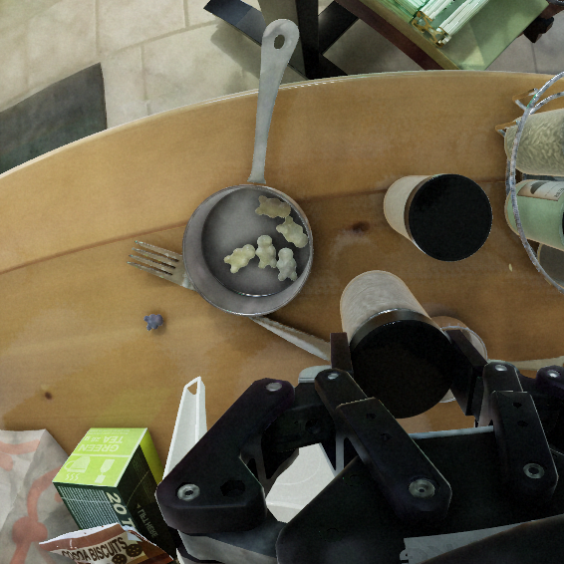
the point at (113, 439)/the point at (101, 497) closer to camera: The point at (101, 497).
distance between the point at (527, 94) and the silver fork at (183, 278): 27.6 cm.
the point at (347, 61) depth value: 102.8 cm.
the silver fork at (183, 278) distance to camera: 29.5 cm.
